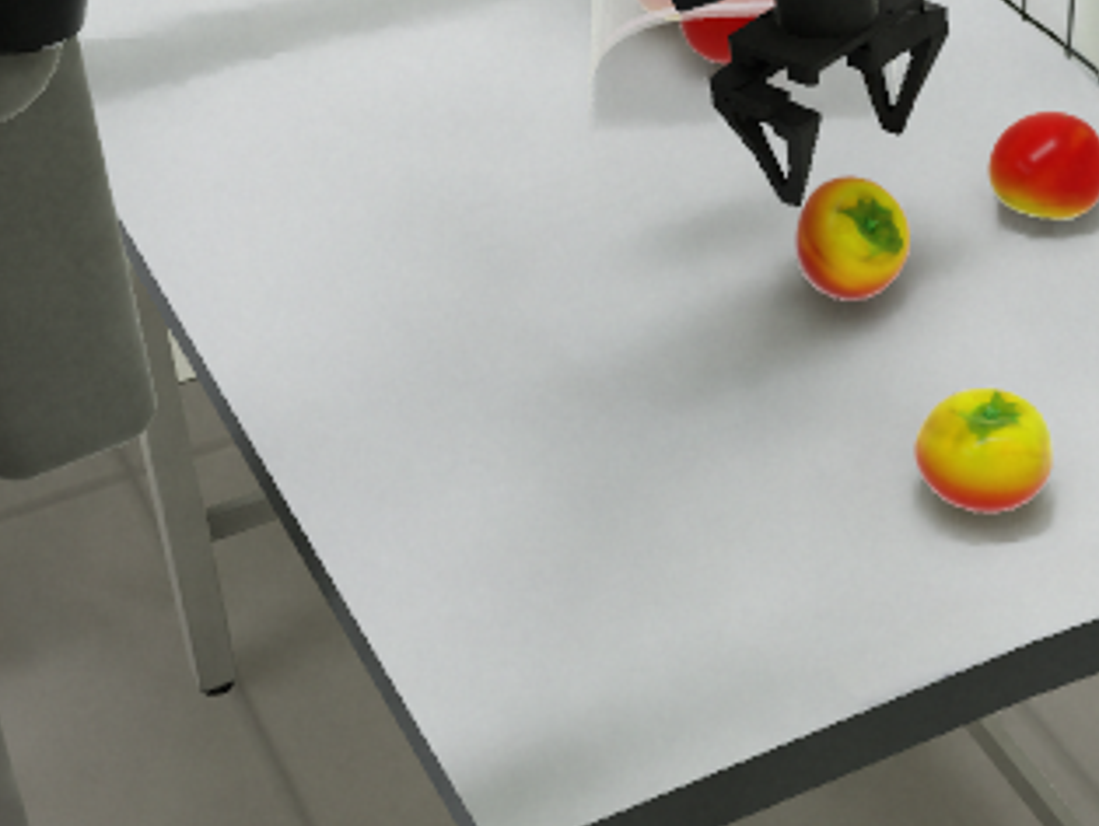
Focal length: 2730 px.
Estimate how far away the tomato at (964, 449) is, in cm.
145.3
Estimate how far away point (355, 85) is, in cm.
182.9
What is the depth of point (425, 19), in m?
1.892
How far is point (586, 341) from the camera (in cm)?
160.2
